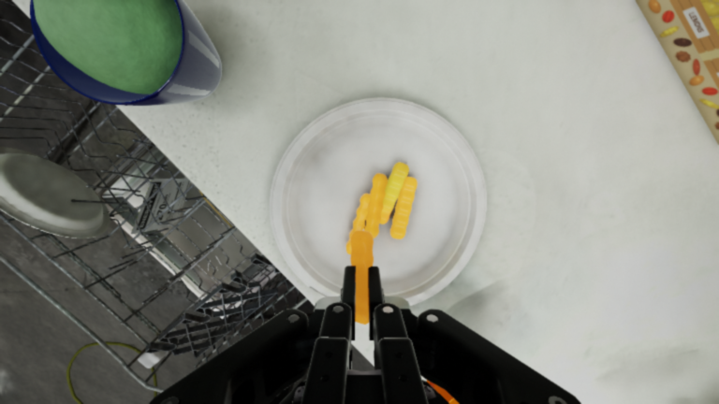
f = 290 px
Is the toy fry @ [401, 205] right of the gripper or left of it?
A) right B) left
A

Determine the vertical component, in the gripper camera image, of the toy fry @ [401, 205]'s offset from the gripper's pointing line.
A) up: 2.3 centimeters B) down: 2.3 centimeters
A

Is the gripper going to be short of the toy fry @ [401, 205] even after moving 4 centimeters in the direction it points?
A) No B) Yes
B

